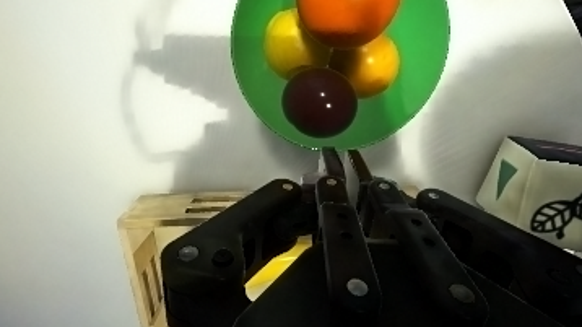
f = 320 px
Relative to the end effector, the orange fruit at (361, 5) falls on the right.
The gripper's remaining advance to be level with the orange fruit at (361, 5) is 0.05 m.
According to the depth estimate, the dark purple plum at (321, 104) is 0.22 m from the camera.
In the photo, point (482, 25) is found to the right of the gripper.
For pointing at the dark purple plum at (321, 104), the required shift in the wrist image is up.
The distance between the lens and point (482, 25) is 0.29 m.
